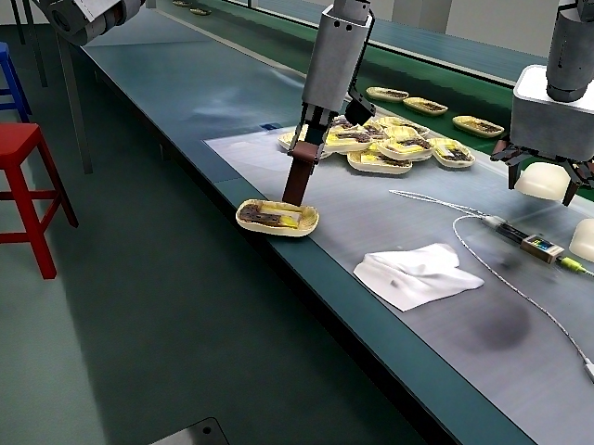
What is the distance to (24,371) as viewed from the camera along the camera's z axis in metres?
1.294

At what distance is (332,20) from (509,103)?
883 millimetres

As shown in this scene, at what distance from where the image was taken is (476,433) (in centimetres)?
34.2

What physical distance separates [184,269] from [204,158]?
3.478 ft

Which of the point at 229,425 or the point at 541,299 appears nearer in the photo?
the point at 541,299

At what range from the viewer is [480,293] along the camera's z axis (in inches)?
18.87

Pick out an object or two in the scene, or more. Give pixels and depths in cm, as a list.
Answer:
- white cloth [402,281]: 48.2 cm
- small electronic display [544,248]: 53.5 cm
- cream rounded tray [264,220]: 54.9 cm

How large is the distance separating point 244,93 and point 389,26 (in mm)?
1274

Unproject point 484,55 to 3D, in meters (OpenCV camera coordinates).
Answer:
(0.642, -0.575, 1.604)

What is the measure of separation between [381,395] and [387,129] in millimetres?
799

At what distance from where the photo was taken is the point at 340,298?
0.463 meters

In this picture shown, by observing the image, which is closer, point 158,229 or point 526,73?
point 526,73

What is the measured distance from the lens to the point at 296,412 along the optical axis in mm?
1228

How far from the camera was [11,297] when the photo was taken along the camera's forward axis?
1.548 m

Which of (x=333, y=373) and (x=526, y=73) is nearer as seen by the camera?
(x=526, y=73)

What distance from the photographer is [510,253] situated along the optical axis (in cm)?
54.6

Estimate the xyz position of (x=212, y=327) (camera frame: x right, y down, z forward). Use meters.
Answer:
(-0.268, 0.333, 1.476)

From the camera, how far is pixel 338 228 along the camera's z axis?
1.882 feet
